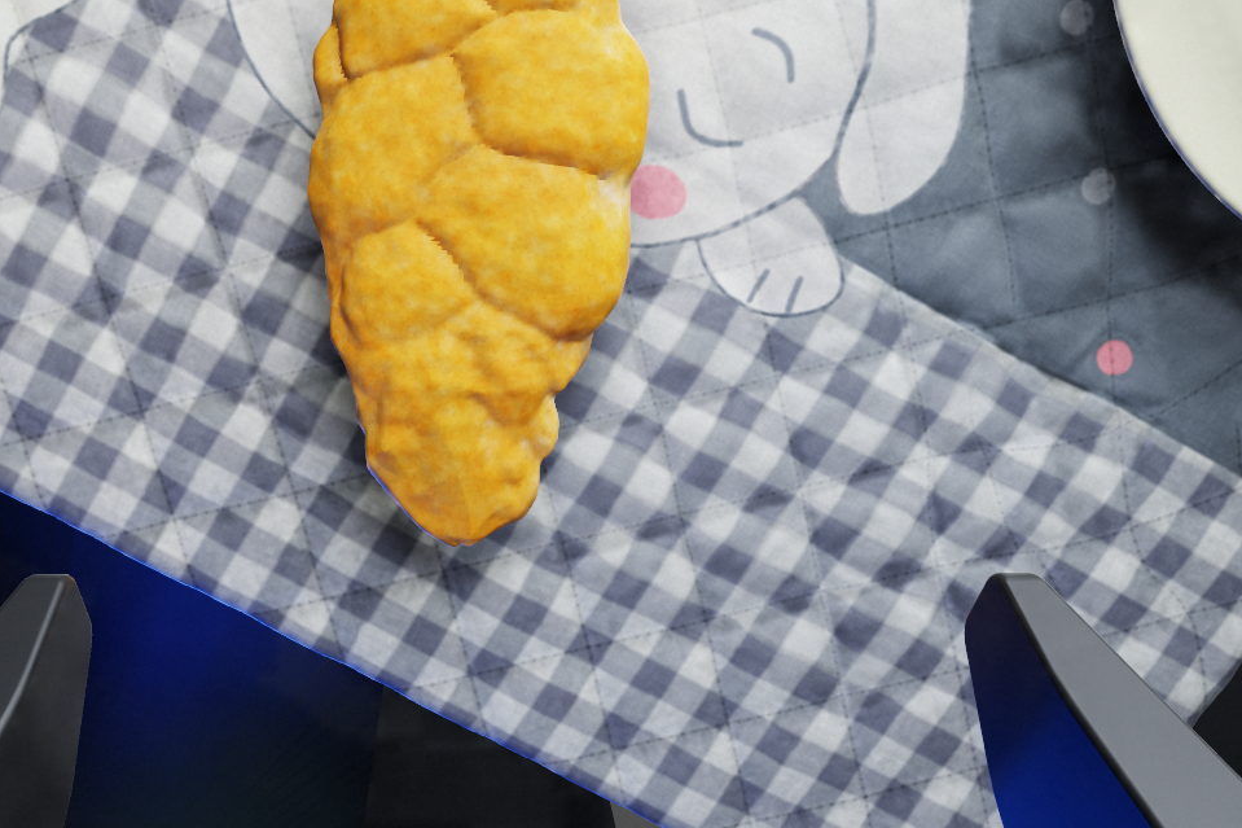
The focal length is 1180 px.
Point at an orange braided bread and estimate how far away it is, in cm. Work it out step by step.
Position in the image: (536, 96)
Endpoints: (310, 212), (630, 225)
Size in pixels = √((630 − 310)² + (225 − 212)²) = 320 px
True size ≈ 7.7 cm
Depth = focal length × true size / size in pixels = 1180 × 7.7 / 320 = 28.4 cm
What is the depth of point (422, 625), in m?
0.338
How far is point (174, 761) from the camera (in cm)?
90.6
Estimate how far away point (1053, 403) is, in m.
0.326
